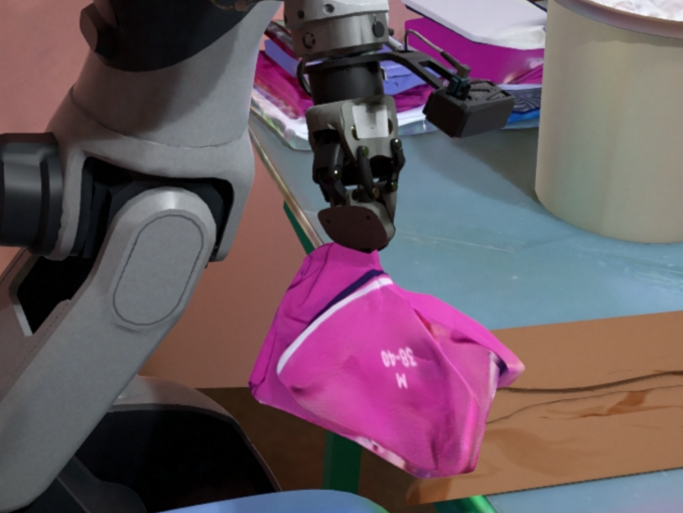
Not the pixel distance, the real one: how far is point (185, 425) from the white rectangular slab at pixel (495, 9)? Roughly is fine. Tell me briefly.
0.8 m
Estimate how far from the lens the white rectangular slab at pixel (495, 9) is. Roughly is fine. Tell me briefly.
Roughly 1.8 m.
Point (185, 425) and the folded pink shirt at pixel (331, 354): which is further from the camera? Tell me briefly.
Point (185, 425), I'd say.
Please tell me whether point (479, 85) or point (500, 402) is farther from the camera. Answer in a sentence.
That's point (500, 402).
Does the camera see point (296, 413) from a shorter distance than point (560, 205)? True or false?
true
